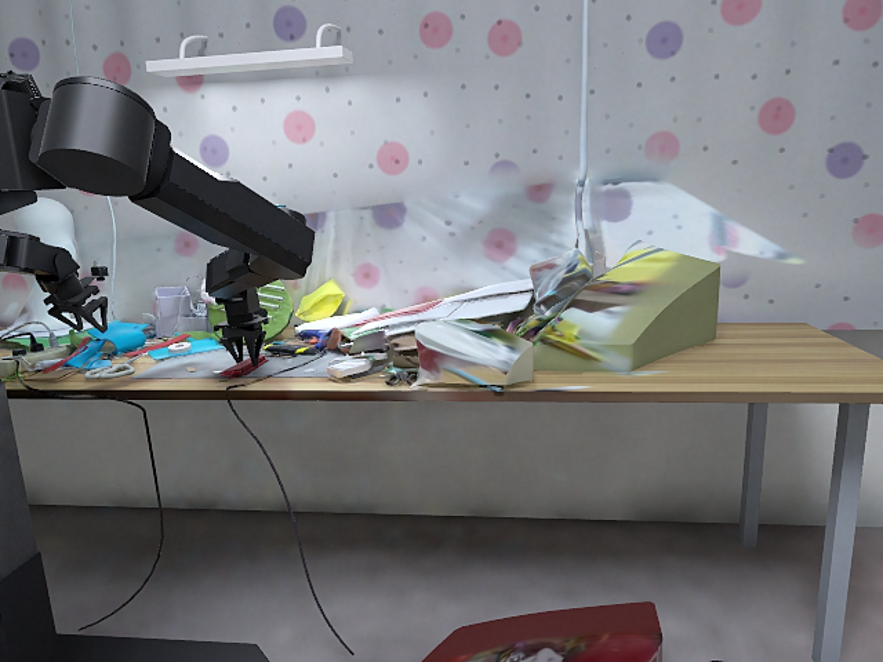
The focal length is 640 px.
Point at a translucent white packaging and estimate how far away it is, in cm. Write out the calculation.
Position in the image: (447, 353)
Opposite edges: (418, 354), (533, 349)
Span in pixels = √((533 - 418)² + (354 - 349)²) = 115 px
True span ≈ 22.4 cm
Depth = focal length × true span / span in pixels = 640 × 22.4 / 115 = 124.7 cm
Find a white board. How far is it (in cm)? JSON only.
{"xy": [504, 288], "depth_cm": 158.3}
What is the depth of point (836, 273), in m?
1.635
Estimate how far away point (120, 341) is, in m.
1.562
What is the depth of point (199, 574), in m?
1.860
